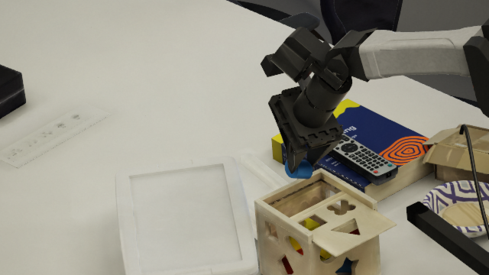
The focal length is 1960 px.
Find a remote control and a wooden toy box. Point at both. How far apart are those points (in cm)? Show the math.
Remote control: at (359, 163), depth ≈ 331.1 cm
Wooden toy box: at (359, 212), depth ≈ 307.6 cm
Gap across the image ≈ 7.5 cm
Depth gap = 331.1 - 307.6 = 23.5 cm
Total distance = √(gap across the image² + depth gap²) = √(7.5² + 23.5²) = 24.7 cm
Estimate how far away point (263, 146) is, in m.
3.515
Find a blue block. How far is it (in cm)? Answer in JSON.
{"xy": [301, 173], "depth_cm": 306.6}
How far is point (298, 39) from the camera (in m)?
2.919
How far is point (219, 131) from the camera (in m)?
3.572
